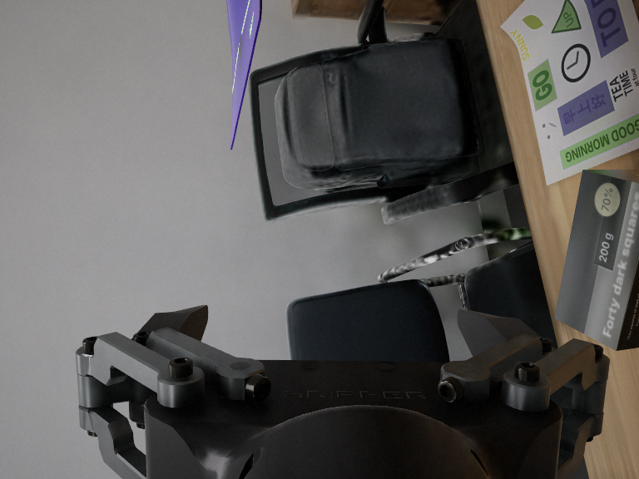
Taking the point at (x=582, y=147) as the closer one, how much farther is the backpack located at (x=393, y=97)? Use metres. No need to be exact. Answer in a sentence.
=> The backpack located at (x=393, y=97) sits 0.7 m further back.
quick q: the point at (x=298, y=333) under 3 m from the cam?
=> yes
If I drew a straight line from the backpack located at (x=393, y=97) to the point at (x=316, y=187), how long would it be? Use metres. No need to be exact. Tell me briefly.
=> Approximately 0.3 m.
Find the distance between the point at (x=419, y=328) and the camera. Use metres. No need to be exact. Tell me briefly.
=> 1.4 m or so.
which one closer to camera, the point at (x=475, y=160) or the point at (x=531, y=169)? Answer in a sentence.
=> The point at (x=531, y=169) sits closer.
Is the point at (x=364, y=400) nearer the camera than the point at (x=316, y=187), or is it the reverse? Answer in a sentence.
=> It's the point at (x=364, y=400).
